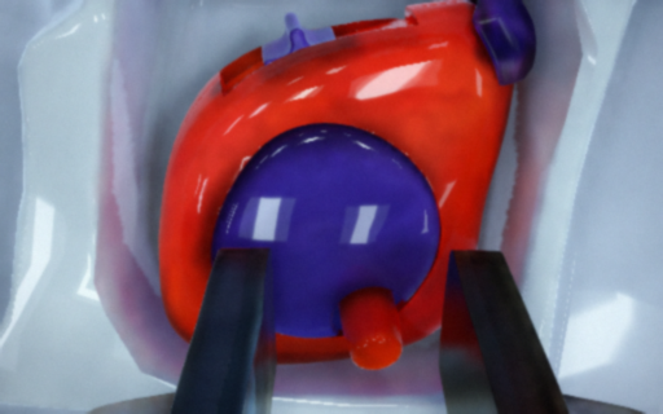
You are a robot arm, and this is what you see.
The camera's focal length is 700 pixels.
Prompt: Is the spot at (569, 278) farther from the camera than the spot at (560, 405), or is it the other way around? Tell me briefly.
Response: the spot at (569, 278)

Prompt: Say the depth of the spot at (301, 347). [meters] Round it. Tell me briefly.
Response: That's 0.11 m.

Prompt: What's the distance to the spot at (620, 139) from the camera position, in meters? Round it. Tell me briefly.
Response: 0.10 m or so.

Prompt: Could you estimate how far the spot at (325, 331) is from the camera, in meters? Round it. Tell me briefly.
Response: I'd say 0.11 m.

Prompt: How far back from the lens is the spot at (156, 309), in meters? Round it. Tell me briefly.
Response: Close to 0.12 m.

